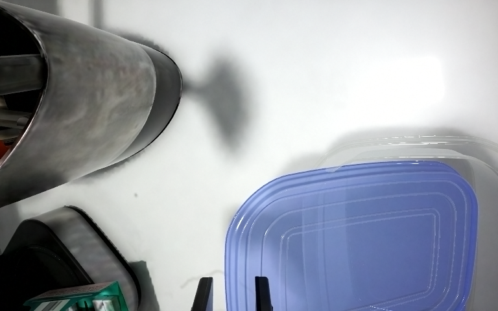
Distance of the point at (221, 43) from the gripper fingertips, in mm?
Approx. 187 millimetres

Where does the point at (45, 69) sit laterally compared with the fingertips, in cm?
8.9 centimetres to the left

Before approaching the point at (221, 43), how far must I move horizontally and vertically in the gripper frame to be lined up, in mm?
15 millimetres to the left, 136 millimetres up

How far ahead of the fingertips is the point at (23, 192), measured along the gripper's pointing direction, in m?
Approx. 0.047 metres

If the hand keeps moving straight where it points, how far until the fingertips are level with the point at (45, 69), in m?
Approx. 0.015 metres

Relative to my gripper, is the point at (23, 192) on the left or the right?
Left

